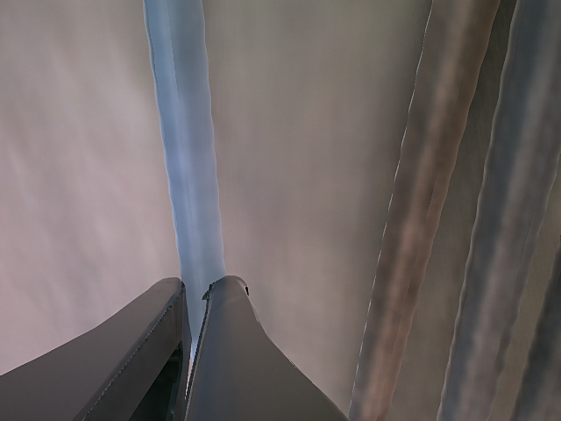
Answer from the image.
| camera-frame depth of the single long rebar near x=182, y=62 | 0.095 m |
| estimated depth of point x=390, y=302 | 0.114 m |
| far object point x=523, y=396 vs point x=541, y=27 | Point x=523, y=396 |
